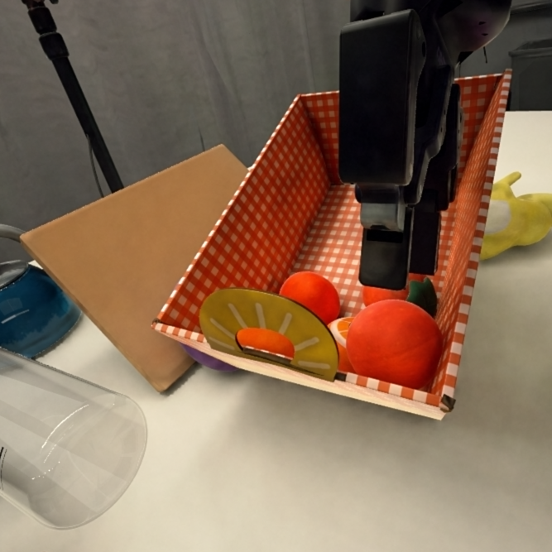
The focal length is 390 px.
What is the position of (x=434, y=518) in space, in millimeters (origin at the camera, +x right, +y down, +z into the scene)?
(84, 128, 209)

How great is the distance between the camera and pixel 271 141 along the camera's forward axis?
0.33m

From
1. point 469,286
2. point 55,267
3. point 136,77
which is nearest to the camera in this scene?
point 469,286

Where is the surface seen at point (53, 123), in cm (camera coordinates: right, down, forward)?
(-57.3, -39.4, 99.6)

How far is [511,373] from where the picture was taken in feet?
0.89

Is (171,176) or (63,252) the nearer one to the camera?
(63,252)

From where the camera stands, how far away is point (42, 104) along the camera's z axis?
3.181 feet

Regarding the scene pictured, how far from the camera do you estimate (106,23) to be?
1.02m

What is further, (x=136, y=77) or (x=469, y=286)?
(x=136, y=77)

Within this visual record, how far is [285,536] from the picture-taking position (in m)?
0.22

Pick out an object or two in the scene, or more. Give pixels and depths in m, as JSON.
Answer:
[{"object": "clear plastic bottle", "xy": [40, 410], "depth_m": 0.228}]

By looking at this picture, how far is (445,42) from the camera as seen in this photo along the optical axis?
0.589 ft

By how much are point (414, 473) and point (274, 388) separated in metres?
0.12

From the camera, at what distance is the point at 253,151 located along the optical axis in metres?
1.51

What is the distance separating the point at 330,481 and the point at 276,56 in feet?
5.19

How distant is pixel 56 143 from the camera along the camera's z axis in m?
1.01

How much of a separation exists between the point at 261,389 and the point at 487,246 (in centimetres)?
25.8

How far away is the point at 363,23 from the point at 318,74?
1.70 metres
